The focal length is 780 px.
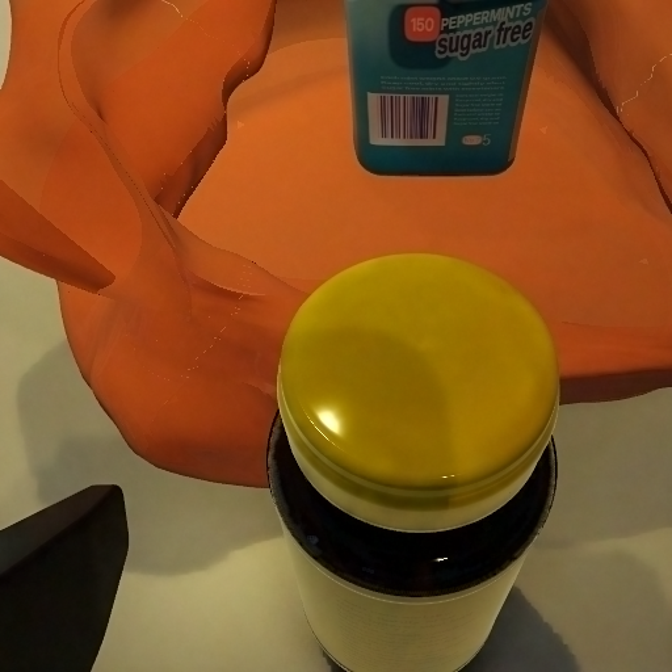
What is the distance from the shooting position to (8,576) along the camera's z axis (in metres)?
0.08

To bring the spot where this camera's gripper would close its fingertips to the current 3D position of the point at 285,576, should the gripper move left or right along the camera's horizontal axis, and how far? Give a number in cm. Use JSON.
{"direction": "left", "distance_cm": 2.6}

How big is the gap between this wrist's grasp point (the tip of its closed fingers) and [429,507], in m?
0.01

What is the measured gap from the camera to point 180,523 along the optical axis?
212 mm

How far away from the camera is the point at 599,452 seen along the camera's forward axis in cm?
21.9

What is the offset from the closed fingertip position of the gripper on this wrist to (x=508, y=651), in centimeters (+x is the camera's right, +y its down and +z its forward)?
(2.9, 5.1, 7.8)

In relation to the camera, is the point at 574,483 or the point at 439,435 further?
the point at 574,483

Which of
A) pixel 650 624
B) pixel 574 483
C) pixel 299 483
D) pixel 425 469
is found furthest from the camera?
pixel 574 483

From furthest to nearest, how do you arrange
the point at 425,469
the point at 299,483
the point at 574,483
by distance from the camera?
the point at 574,483 → the point at 299,483 → the point at 425,469

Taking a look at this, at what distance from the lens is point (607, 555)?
202 millimetres

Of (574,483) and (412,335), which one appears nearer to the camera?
(412,335)

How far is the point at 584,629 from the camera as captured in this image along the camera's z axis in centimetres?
19.2

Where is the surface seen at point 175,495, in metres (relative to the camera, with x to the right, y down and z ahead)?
(-0.045, 0.044, 0.217)

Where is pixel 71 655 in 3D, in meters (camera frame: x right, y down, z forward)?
(-0.032, 0.038, 0.093)

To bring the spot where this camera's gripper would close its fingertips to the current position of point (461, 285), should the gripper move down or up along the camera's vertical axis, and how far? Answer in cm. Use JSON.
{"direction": "up", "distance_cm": 3.3}

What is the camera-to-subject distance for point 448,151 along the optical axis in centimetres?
26.3

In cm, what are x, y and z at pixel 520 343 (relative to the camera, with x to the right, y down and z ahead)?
(2.6, 0.1, 10.9)

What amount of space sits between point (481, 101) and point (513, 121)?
0.01 metres

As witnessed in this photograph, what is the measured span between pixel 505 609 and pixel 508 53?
0.513 feet

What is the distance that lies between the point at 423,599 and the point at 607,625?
94mm

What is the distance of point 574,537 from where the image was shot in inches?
8.09

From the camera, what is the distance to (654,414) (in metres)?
0.23

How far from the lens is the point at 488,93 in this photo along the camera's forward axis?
243mm

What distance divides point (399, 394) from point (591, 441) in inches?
5.27

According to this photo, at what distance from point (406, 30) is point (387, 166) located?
0.05 m

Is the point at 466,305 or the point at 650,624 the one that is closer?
the point at 466,305
